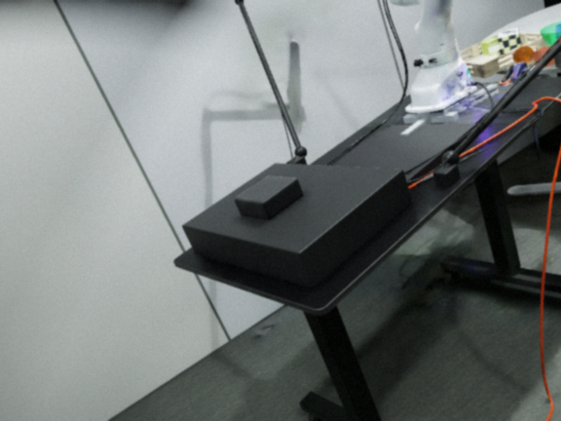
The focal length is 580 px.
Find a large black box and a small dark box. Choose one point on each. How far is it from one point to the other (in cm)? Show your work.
Large black box: at (302, 242), depth ≈ 118.8 cm
Small dark box: at (273, 198), depth ≈ 133.9 cm
Gap across the image ≈ 11.2 cm
Depth gap = 133.9 - 118.8 = 15.1 cm
Total distance = √(gap across the image² + depth gap²) = √(11.2² + 15.1²) = 18.8 cm
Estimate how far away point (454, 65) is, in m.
1.72
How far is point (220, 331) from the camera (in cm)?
253.8
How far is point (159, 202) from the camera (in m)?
2.29
